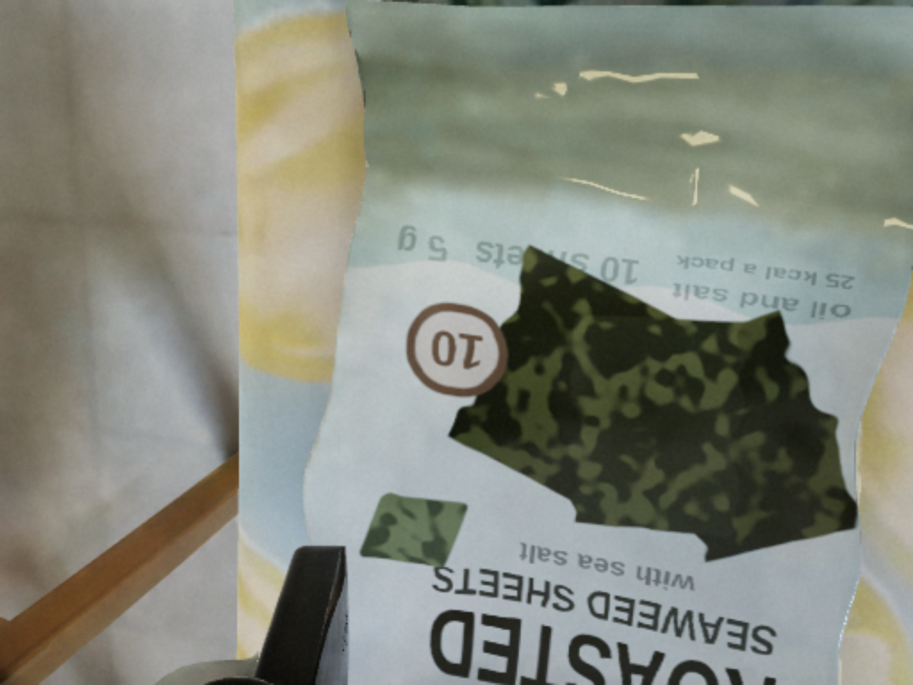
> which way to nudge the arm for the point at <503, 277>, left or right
Easy: left.
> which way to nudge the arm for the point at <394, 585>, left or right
Easy: left.
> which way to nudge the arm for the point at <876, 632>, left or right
Easy: right.
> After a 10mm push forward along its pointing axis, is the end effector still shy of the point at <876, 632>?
Yep.
